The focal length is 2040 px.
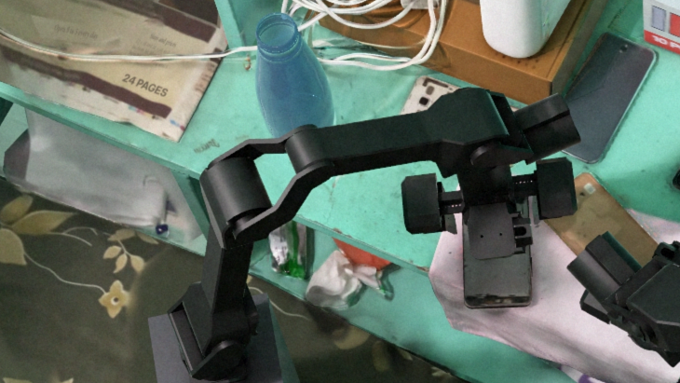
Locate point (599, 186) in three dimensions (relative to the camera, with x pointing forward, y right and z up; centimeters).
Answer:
(234.7, 30.0, 0.5)

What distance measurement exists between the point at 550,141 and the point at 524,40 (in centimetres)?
24.1

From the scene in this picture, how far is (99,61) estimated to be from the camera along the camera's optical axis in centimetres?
249.1

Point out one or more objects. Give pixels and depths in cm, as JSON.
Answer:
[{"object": "white retail box", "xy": [676, 39], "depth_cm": 238.5}, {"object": "blue plastic water bottle", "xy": [301, 91], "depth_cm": 228.5}]

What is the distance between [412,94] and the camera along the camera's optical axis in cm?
241.7

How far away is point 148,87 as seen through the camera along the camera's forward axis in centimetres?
246.8

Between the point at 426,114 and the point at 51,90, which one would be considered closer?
the point at 426,114

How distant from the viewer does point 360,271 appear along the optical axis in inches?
105.64

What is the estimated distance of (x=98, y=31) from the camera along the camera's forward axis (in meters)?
2.509

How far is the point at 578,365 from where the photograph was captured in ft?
7.745

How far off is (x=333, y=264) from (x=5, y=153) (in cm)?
48.2

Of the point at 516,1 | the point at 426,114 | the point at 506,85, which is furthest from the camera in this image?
the point at 506,85

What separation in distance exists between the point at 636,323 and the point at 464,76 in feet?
1.802

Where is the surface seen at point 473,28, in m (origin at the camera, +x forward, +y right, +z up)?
(2.365, 0.155, 0.190)

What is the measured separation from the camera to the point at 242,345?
7.200 feet

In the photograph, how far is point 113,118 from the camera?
2455 millimetres

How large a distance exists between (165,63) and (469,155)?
1.901 feet

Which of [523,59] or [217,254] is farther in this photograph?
[523,59]
